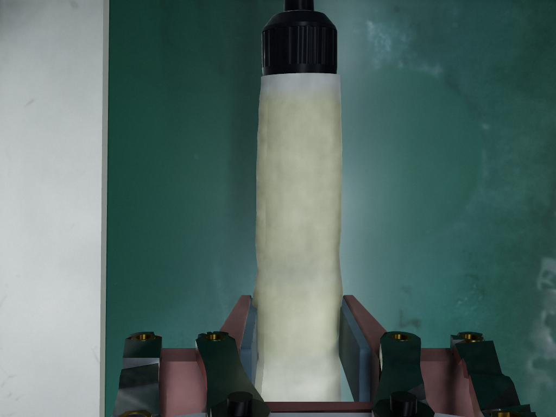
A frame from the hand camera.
(1) Camera-wise, the point at 341,336 or the point at 340,248, which is closer?
Solution: the point at 341,336
(2) For the point at 525,168 and the point at 346,312, how much farther from the camera is the first?
Solution: about 9 inches
(3) Tell me by how much the point at 2,108 is farther from the camera than the point at 541,309.
Solution: about 28 inches
